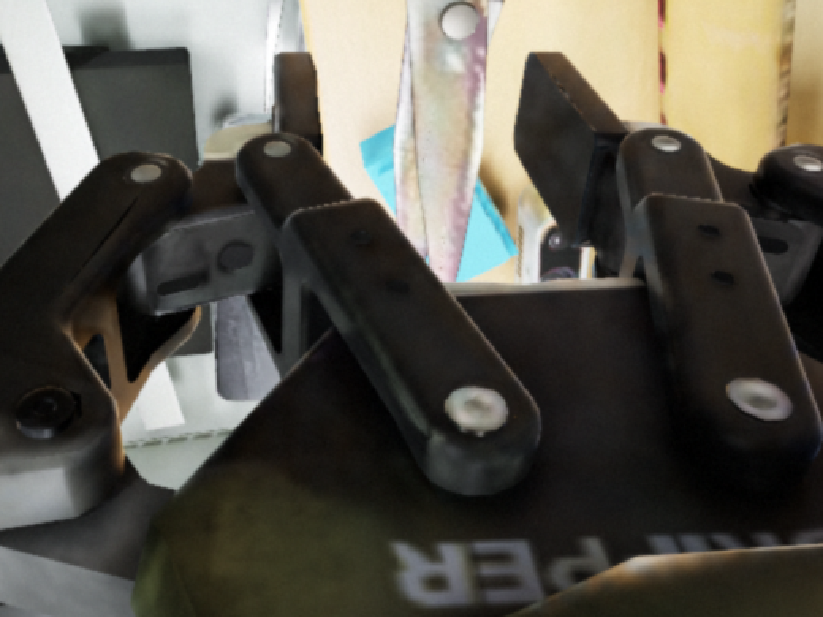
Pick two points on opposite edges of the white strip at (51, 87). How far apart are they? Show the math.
Real size ≈ 2.6 cm
Edges: (22, 98), (72, 81)
Size in pixels = √((72 - 22)² + (98 - 81)²) = 53 px
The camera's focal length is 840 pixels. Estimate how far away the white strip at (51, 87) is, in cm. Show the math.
Distance = focal length × real size / size in pixels = 840 × 2.6 / 53 = 41.2 cm
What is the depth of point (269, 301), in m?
0.127
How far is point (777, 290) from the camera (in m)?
0.125
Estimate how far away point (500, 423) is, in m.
0.072
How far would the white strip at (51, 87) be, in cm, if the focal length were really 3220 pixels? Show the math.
Distance = focal length × real size / size in pixels = 3220 × 2.6 / 53 = 158.0 cm
